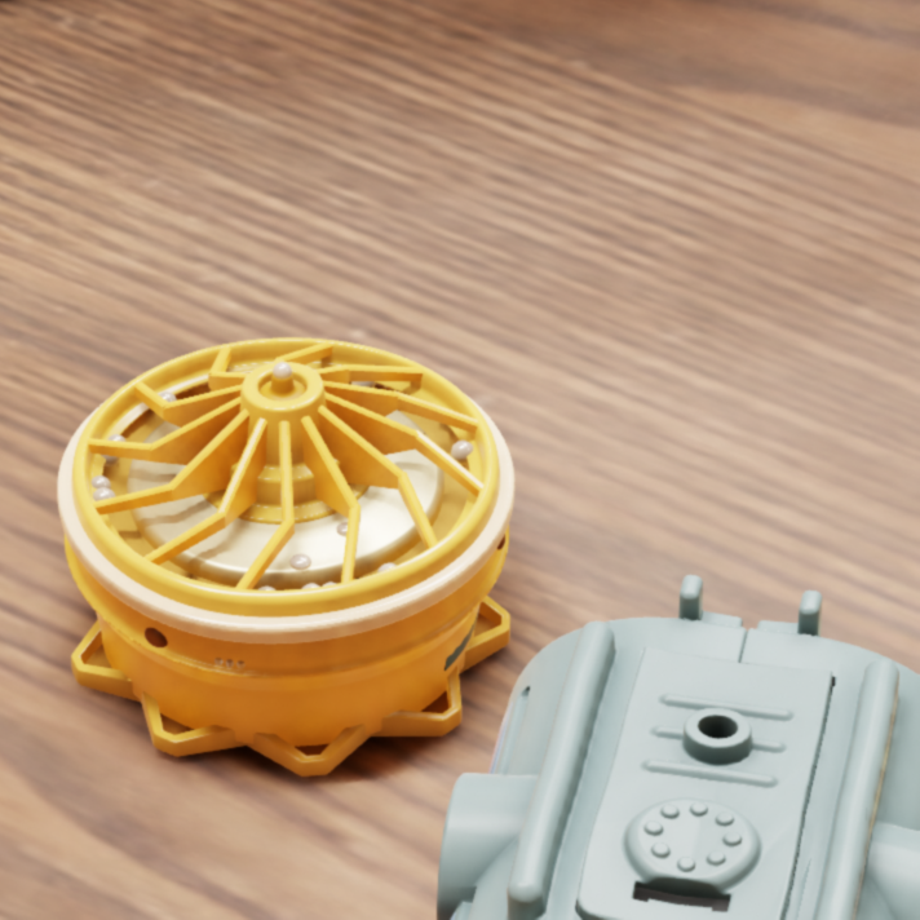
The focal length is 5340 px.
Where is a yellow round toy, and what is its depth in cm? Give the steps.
Position in the image: (270, 564)
Edge pixels: (64, 548), (503, 564)
Apparent size = √((503 - 64)² + (564 - 548)²) = 439 px
Physical size ≈ 4.9 cm
Distance from the camera = focal length × physical size / apparent size = 5340 × 4.9 / 439 = 59.6 cm
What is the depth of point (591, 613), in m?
0.616
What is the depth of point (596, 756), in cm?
49.8
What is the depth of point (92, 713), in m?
0.604
